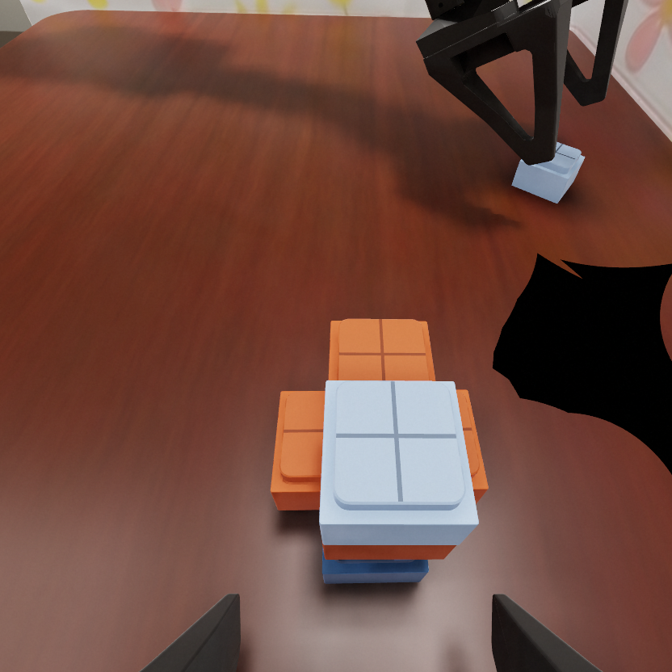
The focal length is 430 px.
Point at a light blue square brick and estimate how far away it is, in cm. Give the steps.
Pixel: (406, 493)
Edge pixels: (399, 381), (399, 545)
Size in pixels = 545 - 381 = 164 px
Physical size ≈ 3.5 cm
Depth = focal length × physical size / size in pixels = 430 × 3.5 / 164 = 9.2 cm
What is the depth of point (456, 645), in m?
0.132
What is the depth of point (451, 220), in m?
0.266
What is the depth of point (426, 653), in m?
0.131
